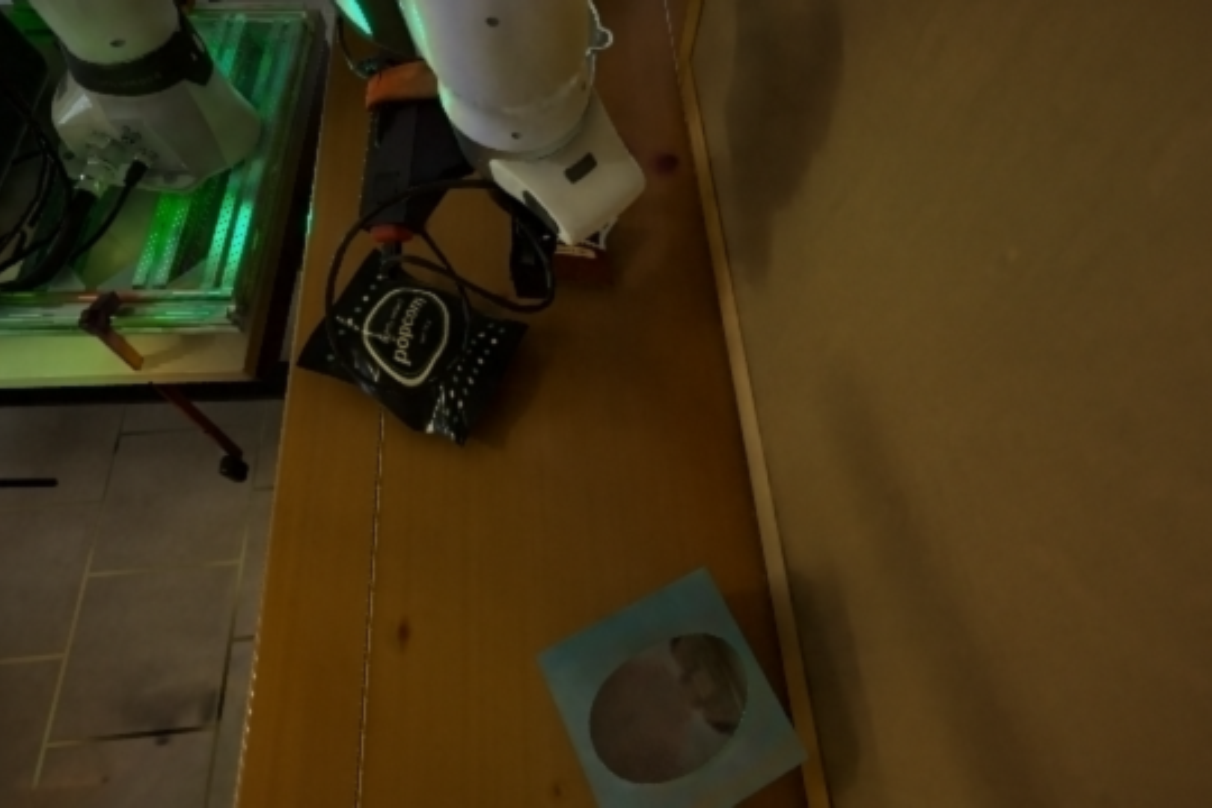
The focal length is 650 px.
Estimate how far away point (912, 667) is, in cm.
31.7
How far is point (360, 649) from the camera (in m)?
0.479
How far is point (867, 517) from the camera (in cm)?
35.5
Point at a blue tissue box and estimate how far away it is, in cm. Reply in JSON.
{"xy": [705, 714], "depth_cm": 41.3}
